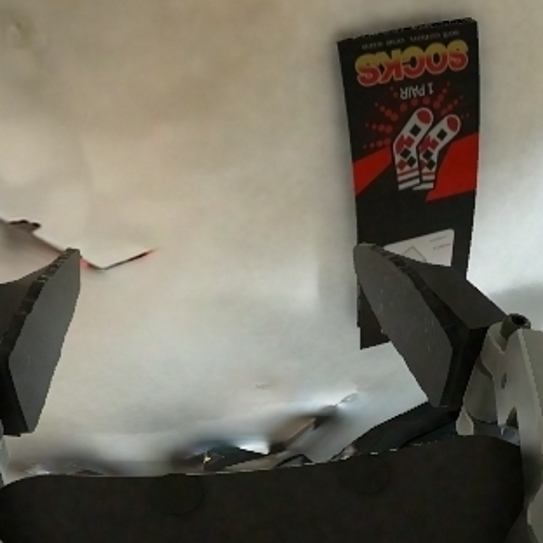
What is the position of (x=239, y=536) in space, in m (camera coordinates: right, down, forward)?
(-0.002, 0.026, 0.039)

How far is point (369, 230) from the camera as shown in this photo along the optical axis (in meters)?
0.219

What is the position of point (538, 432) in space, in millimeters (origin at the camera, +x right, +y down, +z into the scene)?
(31, 18, 44)

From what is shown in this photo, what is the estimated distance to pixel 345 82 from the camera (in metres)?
0.173

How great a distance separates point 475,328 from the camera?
0.079 m

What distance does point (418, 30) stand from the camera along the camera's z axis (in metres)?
0.163

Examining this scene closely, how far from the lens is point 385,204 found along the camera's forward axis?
0.693ft

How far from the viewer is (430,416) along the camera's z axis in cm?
40.1

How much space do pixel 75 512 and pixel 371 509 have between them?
1.19 inches

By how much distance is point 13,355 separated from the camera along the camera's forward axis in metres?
0.068

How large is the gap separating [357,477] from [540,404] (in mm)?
24

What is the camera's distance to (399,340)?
0.342 feet

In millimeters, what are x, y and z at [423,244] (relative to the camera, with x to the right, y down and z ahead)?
(80, -13, 230)

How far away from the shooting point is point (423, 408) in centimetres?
38.9
